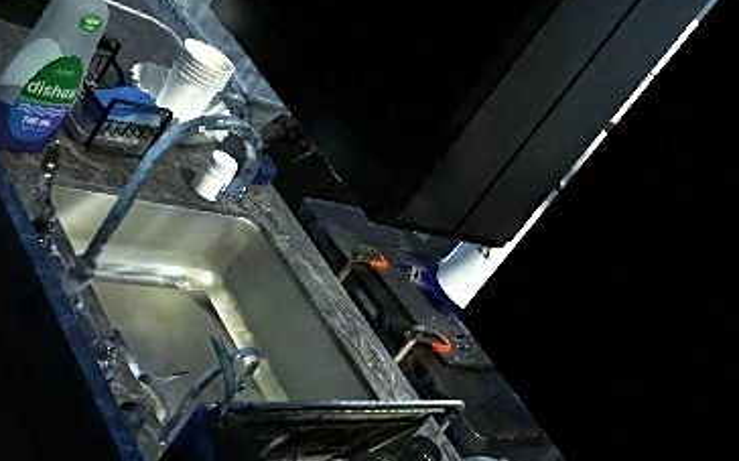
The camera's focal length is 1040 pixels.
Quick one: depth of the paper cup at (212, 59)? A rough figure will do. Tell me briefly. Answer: The paper cup at (212, 59) appears at a camera distance of 1.7 metres.
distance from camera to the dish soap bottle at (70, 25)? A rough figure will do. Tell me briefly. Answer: Looking through the camera, the dish soap bottle at (70, 25) is about 1.3 metres away.
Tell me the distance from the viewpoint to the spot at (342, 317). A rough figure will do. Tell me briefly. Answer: The spot at (342, 317) appears at a camera distance of 1.6 metres.
